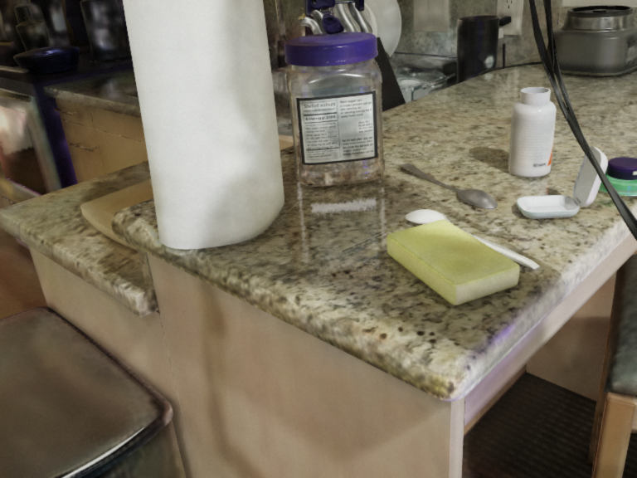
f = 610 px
**I'd like the distance from the camera to the white paper towel roll located at (194, 188). No need to be exact.**
62 centimeters.

**I'd like the distance from the camera to pixel (89, 304). No need to be exact.**
100 centimeters.

**I'd like the distance from the camera to the clear jar located at (341, 155). No need to be exact.**
75 centimeters.

**I'd like the distance from the camera to pixel (114, 281). No need to be exact.**
82 centimeters.

**I'd like the distance from the camera to the white bottle located at (534, 145). No need to be exact.**
73 centimeters.

**I'd like the distance from the camera to pixel (191, 23). No need to be exact.**
56 centimeters.

